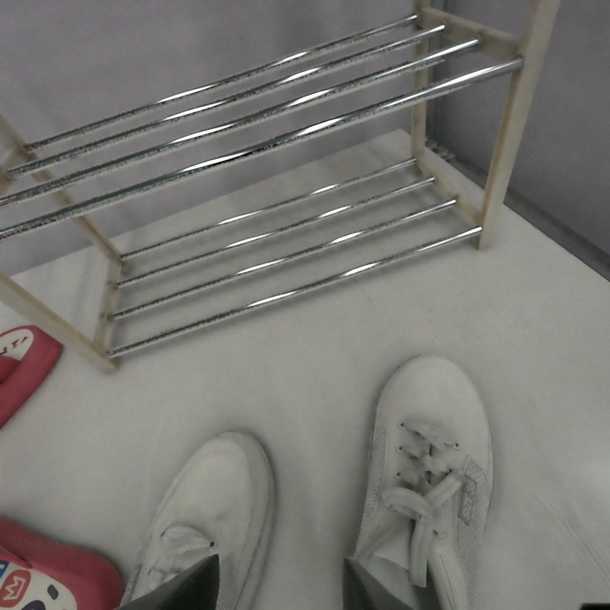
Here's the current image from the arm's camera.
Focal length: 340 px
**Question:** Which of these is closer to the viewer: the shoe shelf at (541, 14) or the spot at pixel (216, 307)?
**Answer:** the shoe shelf at (541, 14)

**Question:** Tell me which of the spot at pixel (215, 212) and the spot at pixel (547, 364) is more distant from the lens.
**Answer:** the spot at pixel (215, 212)

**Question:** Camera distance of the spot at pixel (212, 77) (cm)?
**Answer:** 46.9 cm

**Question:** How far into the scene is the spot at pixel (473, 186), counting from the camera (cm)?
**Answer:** 46.3 cm

